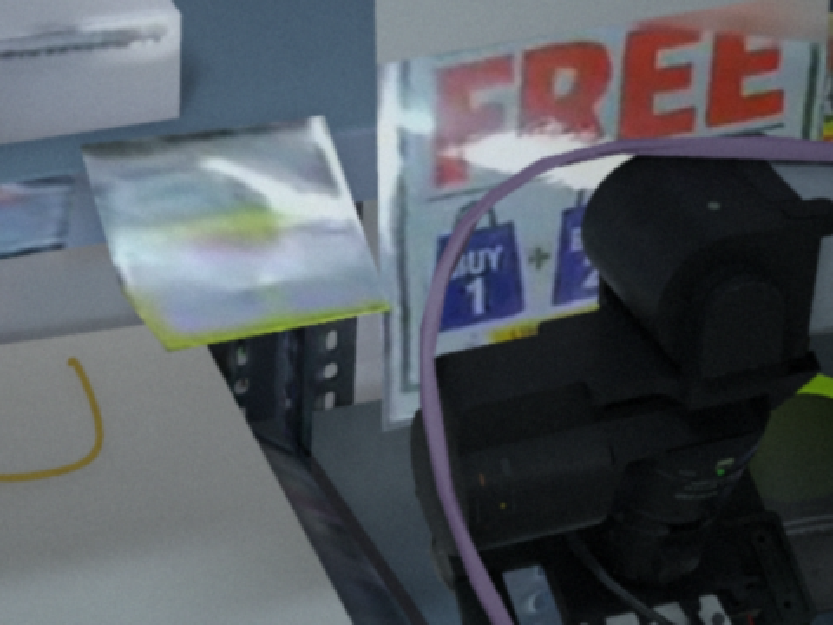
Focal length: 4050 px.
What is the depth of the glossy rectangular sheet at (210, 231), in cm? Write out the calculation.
Actual size ~ 10.4 cm
Opposite edges: (109, 251), (353, 204)
Apparent size = sqrt((353 - 109)**2 + (251 - 204)**2) = 248 px
Depth = focal length * actual size / apparent size = 4050 * 10.4 / 248 = 169.8 cm
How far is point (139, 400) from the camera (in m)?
2.08
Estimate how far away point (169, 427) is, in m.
2.06
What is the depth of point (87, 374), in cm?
209.2
